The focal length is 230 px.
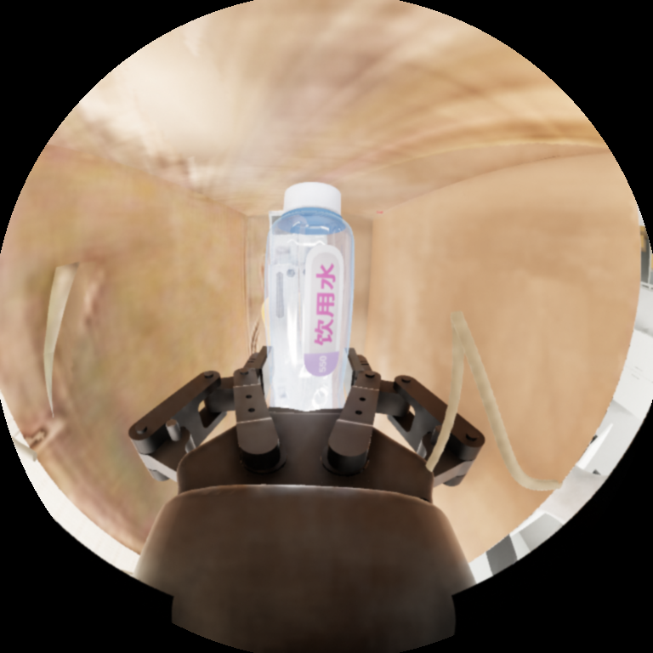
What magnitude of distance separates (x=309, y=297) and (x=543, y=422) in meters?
0.110

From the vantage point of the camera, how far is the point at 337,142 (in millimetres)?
62

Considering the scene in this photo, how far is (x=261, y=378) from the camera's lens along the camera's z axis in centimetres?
12.1

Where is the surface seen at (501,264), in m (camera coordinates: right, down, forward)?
(0.065, -0.023, 0.066)

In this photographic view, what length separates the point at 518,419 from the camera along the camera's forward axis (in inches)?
2.16

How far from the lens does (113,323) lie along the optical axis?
6.3 centimetres

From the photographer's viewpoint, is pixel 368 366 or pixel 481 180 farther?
pixel 368 366

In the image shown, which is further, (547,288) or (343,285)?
(343,285)

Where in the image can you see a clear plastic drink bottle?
(297, 262)

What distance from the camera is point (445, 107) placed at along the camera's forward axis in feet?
0.102

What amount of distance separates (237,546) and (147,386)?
10.1 centimetres

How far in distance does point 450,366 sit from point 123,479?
6.23 inches

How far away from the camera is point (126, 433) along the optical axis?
64 mm

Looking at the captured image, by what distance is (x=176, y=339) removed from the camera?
0.115 meters

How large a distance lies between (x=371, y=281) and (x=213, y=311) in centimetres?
18.0

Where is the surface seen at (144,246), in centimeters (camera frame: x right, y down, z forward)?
(-8.8, -3.9, 8.2)

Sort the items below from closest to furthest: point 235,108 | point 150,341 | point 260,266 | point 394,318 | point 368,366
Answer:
1. point 235,108
2. point 150,341
3. point 368,366
4. point 394,318
5. point 260,266

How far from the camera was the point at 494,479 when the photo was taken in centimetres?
5.5
